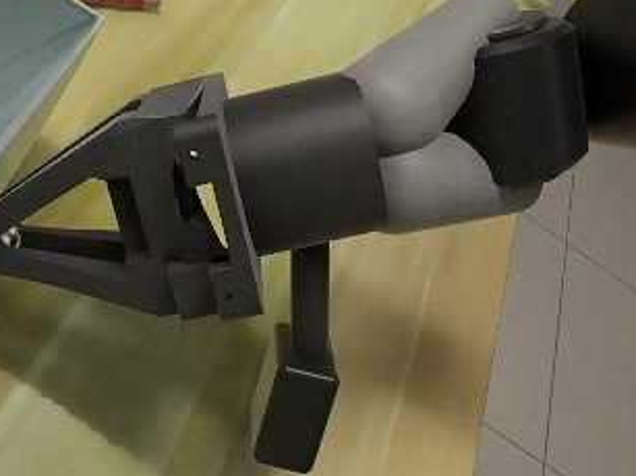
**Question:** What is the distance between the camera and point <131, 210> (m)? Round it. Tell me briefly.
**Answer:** The estimated depth of point <131, 210> from the camera is 0.28 metres.

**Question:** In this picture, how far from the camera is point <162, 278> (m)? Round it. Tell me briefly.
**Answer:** From the viewpoint of this photo, point <162, 278> is 0.28 metres away.

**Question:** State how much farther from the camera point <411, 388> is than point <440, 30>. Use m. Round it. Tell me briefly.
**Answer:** Along the optical axis, point <411, 388> is offset behind point <440, 30> by 0.15 metres.

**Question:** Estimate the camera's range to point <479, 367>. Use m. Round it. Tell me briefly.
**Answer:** The distance between the lens and point <479, 367> is 0.49 metres.

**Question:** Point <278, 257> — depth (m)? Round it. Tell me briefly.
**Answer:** The camera sees point <278, 257> at a depth of 0.45 metres.

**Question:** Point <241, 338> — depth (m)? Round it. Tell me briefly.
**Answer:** Point <241, 338> lies at roughly 0.41 metres from the camera.

